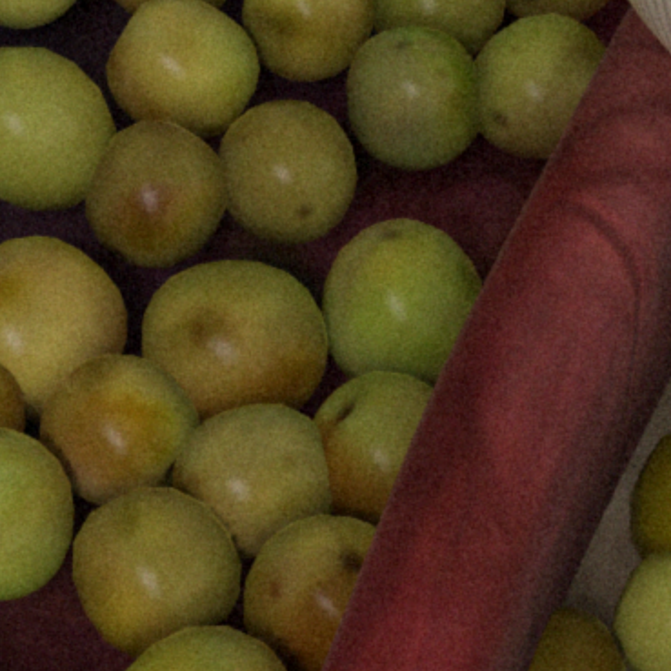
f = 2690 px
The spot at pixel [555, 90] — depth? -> Roughly 612 millimetres.
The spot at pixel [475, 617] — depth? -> Roughly 452 millimetres.
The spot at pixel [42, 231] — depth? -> Roughly 614 millimetres.
